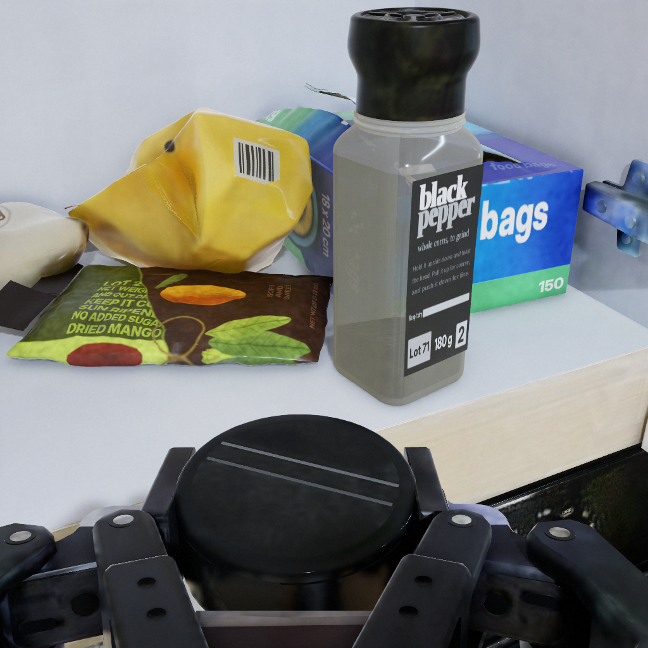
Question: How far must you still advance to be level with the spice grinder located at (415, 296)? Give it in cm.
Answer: Approx. 14.7 cm

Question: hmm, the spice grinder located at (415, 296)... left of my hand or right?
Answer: Right

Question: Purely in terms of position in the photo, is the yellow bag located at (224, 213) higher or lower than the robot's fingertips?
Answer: Higher

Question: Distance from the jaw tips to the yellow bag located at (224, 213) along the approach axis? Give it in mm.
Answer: Approx. 241 mm

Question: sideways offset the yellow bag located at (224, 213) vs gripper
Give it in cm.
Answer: 4.8 cm to the left

